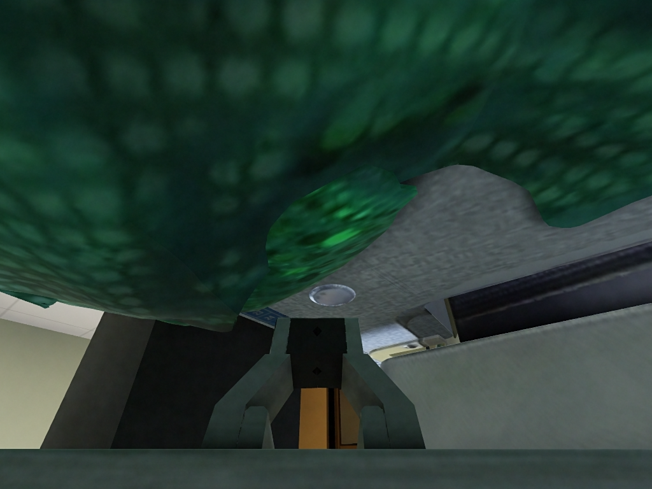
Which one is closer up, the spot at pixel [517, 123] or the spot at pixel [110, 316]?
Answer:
The spot at pixel [517, 123]
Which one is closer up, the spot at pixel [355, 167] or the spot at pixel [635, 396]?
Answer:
The spot at pixel [355, 167]
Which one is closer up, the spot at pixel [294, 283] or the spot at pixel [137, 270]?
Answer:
The spot at pixel [137, 270]
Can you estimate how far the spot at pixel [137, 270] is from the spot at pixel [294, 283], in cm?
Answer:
5.0 cm
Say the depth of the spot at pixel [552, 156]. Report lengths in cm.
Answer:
8.8 cm
